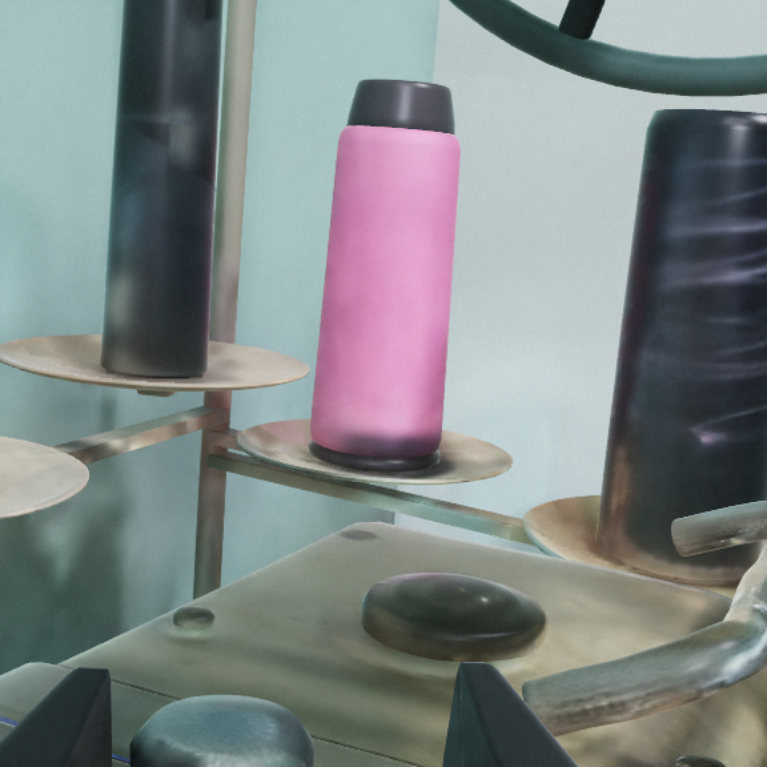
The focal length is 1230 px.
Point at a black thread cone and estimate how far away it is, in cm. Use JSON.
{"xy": [159, 253], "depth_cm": 47.7}
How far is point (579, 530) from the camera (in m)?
0.518
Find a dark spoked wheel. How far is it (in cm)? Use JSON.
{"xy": [714, 79], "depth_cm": 14.5}
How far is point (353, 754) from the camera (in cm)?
15.9
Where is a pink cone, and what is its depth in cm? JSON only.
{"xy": [397, 401], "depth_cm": 53.5}
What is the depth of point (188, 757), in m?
0.099
